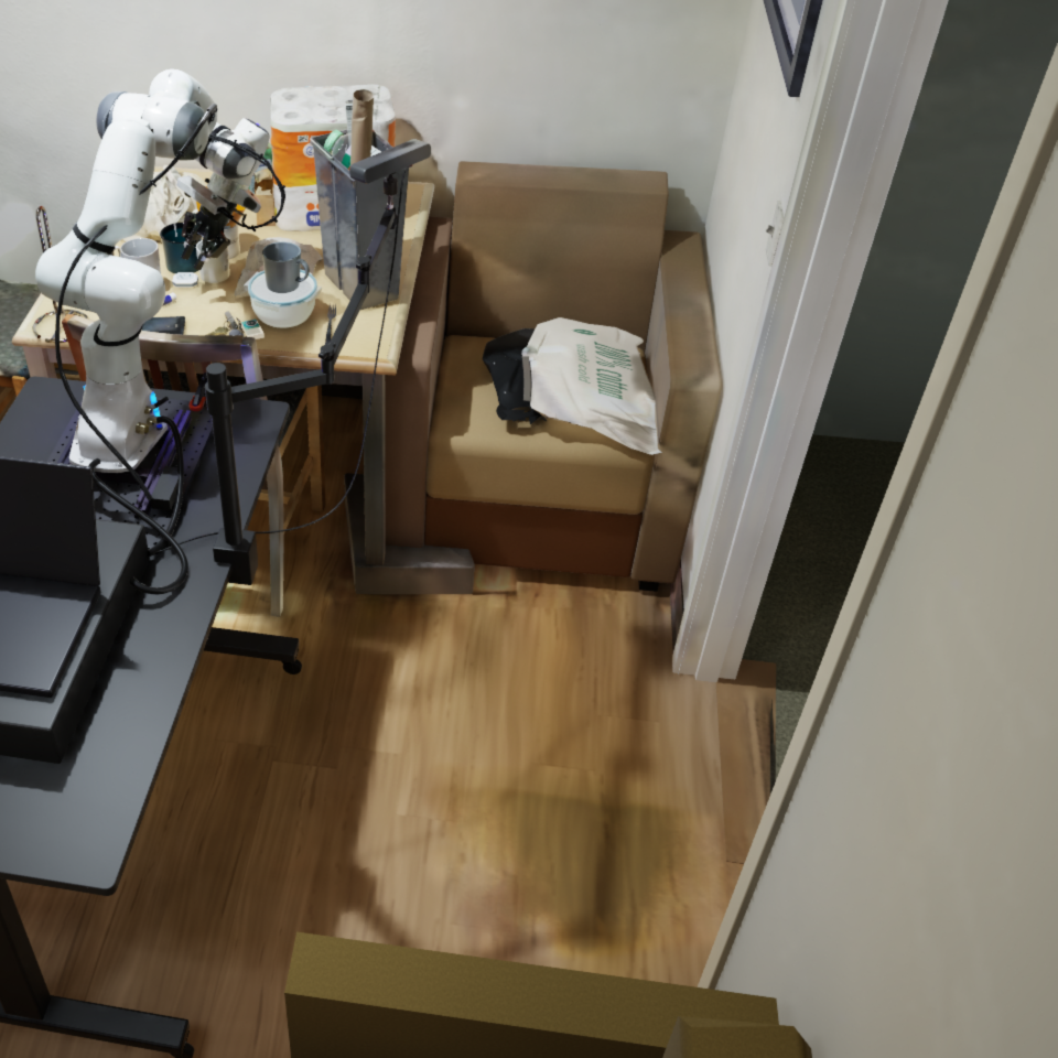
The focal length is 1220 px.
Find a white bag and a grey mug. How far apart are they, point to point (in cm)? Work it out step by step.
White bag: at (573, 373), depth: about 304.4 cm
Grey mug: at (279, 280), depth: about 279.4 cm
Offset across the image: about 74.3 cm
Depth offset = 304.4 - 279.4 = 25.0 cm
Distance = sqrt(offset across the image^2 + depth offset^2) = sqrt(74.3^2 + 25.0^2) = 78.4 cm
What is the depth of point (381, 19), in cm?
312.6
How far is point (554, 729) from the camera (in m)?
2.962
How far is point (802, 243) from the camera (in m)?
2.248
